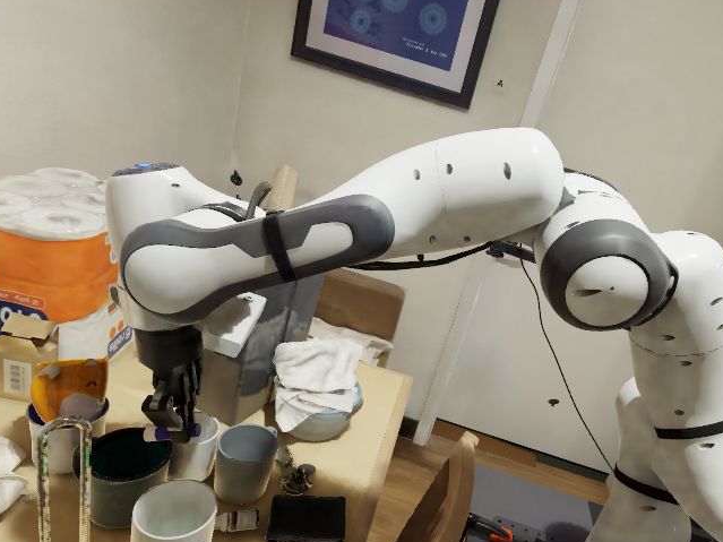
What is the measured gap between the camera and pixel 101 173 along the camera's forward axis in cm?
137.3

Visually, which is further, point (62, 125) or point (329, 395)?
point (62, 125)

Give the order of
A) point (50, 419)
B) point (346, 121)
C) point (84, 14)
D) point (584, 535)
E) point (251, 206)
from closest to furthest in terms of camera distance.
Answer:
point (251, 206) → point (50, 419) → point (584, 535) → point (84, 14) → point (346, 121)

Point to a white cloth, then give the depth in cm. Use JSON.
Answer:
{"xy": [302, 372], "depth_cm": 92.9}

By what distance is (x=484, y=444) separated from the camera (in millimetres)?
2231

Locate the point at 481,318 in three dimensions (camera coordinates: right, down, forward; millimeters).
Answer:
(546, 215, 2123)

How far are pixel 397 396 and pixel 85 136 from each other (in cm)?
94.9

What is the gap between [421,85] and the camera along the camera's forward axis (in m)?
1.694

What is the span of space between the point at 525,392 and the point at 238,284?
1.993 meters

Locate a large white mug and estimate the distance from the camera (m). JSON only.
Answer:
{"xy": [171, 509], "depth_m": 0.661}

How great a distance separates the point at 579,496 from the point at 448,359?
88.1cm

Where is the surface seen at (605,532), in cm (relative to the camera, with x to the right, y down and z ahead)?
(33.3, 35.7, 60.7)

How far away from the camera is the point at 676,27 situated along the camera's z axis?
1.610 metres

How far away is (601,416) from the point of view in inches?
82.66

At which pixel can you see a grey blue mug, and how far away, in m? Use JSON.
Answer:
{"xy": [252, 466], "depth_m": 0.744}

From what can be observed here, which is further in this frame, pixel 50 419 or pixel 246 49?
pixel 246 49

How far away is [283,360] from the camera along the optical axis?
0.922 meters

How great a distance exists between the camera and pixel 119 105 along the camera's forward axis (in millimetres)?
1362

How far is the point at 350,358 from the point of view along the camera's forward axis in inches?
40.12

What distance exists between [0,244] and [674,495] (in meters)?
1.013
